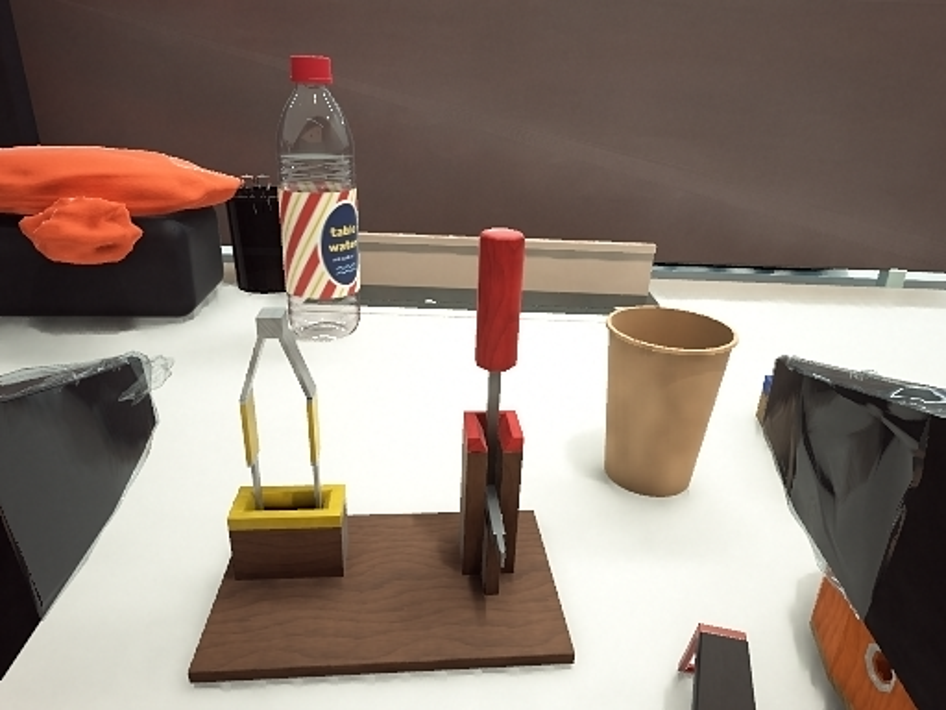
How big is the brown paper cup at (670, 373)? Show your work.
Physical size ≈ 11.1 cm
Edges: (669, 497), (672, 307)
Size in the image = sqrt((672 - 669)^2 + (497 - 307)^2) = 190 px
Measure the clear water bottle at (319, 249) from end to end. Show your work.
Physical size ≈ 20.6 cm
Edges: (311, 83), (324, 340)
Size in the image = sqrt((324 - 311)^2 + (340 - 83)^2) = 257 px
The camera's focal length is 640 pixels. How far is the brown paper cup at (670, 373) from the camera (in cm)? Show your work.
Depth = focal length * physical size / size in the image = 640 * 11.1 / 190 = 37.4 cm
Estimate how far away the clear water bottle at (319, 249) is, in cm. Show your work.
Depth = focal length * physical size / size in the image = 640 * 20.6 / 257 = 51.3 cm
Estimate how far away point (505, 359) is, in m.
0.259
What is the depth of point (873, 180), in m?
0.754
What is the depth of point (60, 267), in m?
0.564
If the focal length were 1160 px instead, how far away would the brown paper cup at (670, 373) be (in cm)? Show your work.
Depth = focal length * physical size / size in the image = 1160 * 11.1 / 190 = 67.8 cm
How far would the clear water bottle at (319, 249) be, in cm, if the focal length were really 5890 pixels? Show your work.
Depth = focal length * physical size / size in the image = 5890 * 20.6 / 257 = 472.1 cm
